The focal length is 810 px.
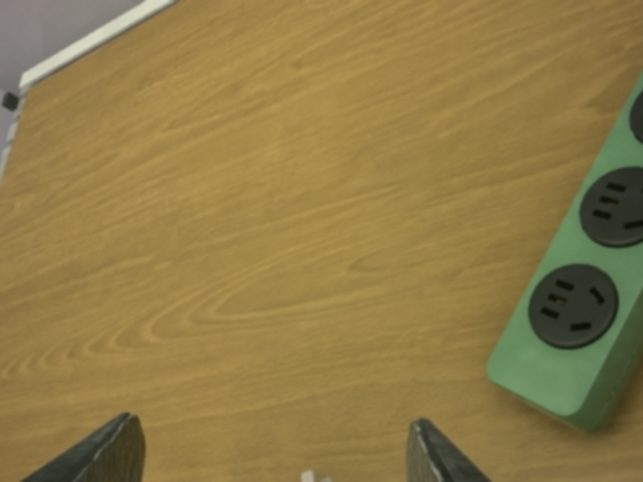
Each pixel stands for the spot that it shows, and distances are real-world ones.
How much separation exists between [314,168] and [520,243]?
15.5 centimetres

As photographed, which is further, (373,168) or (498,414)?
(373,168)

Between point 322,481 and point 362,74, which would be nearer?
point 322,481

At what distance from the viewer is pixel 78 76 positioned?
750mm

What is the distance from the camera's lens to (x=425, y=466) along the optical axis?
0.414 feet

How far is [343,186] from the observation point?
0.473m

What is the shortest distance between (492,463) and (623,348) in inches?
3.01

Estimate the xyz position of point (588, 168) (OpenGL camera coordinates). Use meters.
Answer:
(0.124, 0.034, -0.380)

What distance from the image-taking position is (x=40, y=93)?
786 millimetres

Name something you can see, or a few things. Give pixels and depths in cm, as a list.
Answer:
- green power strip (642,165): 33.1 cm

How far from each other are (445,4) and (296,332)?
0.215m

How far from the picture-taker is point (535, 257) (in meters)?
0.377

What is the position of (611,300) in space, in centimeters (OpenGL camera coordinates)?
(11.1, -2.3, -31.3)

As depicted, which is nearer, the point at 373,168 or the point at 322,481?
the point at 322,481

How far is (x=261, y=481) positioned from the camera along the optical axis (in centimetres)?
41.8

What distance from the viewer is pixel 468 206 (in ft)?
1.353

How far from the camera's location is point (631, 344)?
12.46 inches

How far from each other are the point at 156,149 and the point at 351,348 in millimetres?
272
